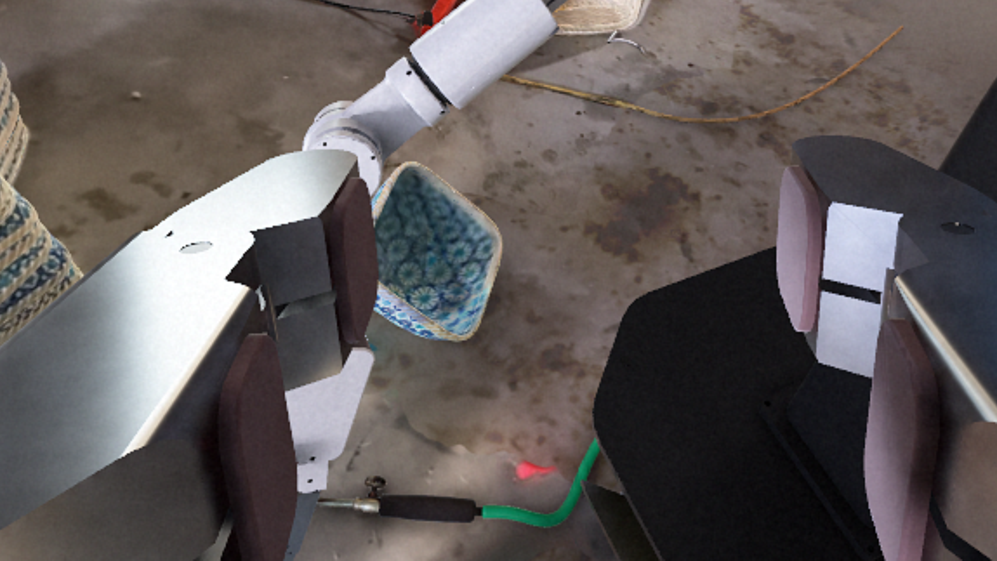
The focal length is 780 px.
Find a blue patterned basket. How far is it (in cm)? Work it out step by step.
Position in the image: (462, 256)
Opposite edges: (436, 175), (436, 340)
Span in the image = 340 - 175 = 165 px
Physical span ≈ 24.0 cm
Depth = focal length · physical span / span in the image = 780 · 24.0 / 165 = 113.5 cm
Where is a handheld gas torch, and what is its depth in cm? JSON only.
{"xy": [445, 513], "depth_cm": 94.0}
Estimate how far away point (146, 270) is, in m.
0.117
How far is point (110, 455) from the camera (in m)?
0.075
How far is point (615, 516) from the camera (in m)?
0.852
